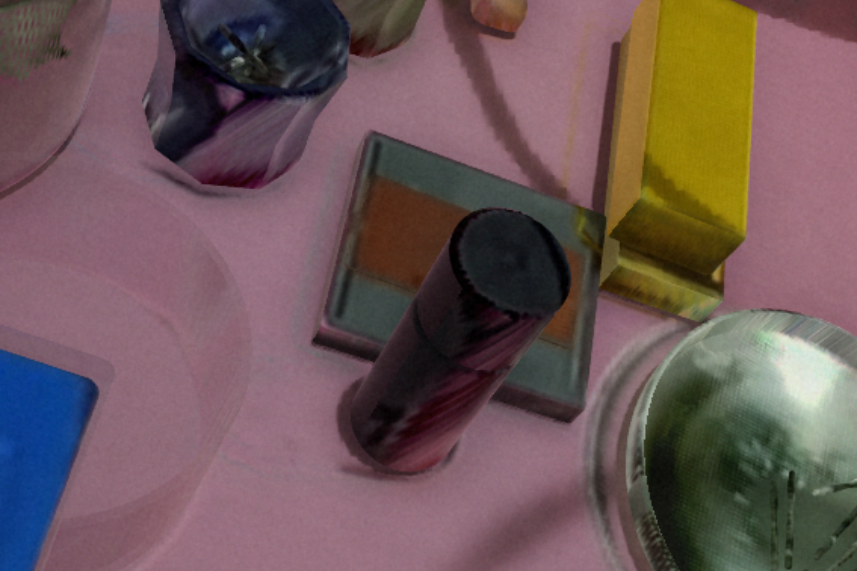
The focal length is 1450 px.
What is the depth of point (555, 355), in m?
0.26
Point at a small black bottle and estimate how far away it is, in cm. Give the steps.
Location: (402, 416)
Edges: (406, 310), (509, 372)
Size in the image = √((509 - 406)² + (372 - 310)²) = 120 px
Physical size ≈ 1.8 cm
Depth = focal length × physical size / size in the image = 1450 × 1.8 / 120 = 21.8 cm
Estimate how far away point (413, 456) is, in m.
0.23
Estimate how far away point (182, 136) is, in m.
0.24
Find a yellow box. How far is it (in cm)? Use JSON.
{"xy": [700, 86], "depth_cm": 28.1}
